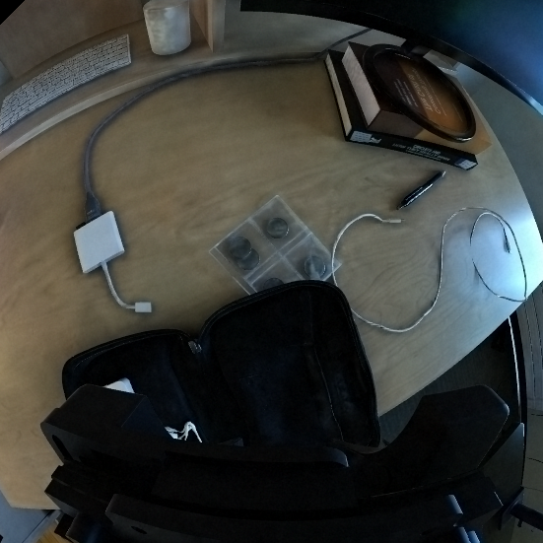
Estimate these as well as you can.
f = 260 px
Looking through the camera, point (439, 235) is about 0.325 metres away.
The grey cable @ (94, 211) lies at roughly 0.255 metres from the camera.
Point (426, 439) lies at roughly 0.040 metres from the camera.
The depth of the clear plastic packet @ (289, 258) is 0.283 metres.
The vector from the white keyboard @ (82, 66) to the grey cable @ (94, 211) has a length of 0.299 metres.
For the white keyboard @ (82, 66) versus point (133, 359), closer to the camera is point (133, 359).
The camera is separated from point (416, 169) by 0.339 metres.
